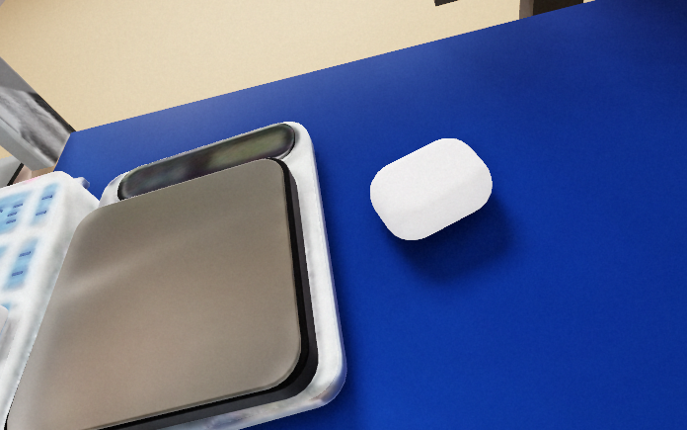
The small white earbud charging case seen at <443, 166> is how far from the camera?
It's 233 mm away.
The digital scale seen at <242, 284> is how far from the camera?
It's 209 mm away.
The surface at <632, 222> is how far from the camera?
It's 216 mm away.
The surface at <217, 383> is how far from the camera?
It's 184 mm away.
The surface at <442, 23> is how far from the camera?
It's 1602 mm away.
